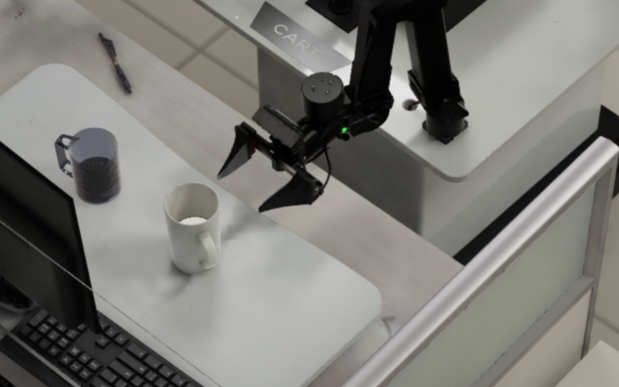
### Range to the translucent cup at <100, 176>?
3.38 m.

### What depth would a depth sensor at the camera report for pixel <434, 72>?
3.40 m.

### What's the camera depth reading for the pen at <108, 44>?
3.70 m.

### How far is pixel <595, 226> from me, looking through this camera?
3.12 m.

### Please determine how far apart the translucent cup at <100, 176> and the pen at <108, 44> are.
0.39 m.

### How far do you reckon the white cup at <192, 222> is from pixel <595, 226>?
0.62 m.

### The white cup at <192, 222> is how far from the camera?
3.34 m.

